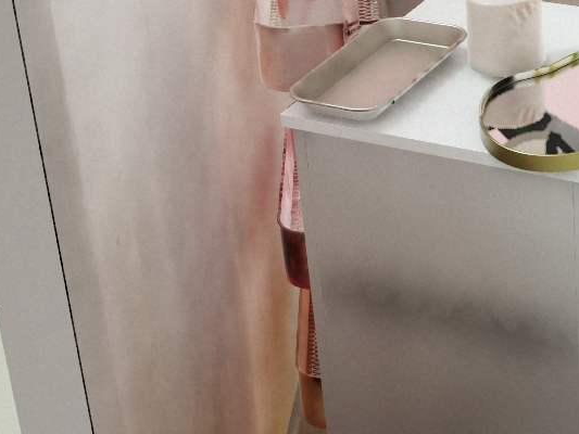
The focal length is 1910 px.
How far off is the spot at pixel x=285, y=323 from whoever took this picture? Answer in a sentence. The picture puts the spot at pixel x=285, y=323 at a depth of 2.99m.
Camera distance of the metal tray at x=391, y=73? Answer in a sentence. The camera is separated from the metal tray at x=391, y=73 by 2.07m.
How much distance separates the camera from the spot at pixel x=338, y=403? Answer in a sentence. Relative to the camera, the spot at pixel x=338, y=403 sits at a depth of 2.18m.
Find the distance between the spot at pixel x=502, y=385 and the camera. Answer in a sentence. From the lens, the spot at pixel x=502, y=385 is about 2.03m away.
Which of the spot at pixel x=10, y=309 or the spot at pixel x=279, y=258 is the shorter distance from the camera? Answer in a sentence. The nearer to the camera, of the spot at pixel x=10, y=309 and the spot at pixel x=279, y=258, is the spot at pixel x=10, y=309.
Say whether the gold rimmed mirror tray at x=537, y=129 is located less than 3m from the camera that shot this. Yes
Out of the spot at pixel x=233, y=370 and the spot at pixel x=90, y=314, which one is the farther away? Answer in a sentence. Comparing how far the spot at pixel x=233, y=370 and the spot at pixel x=90, y=314 are from the camera, the farther is the spot at pixel x=233, y=370.
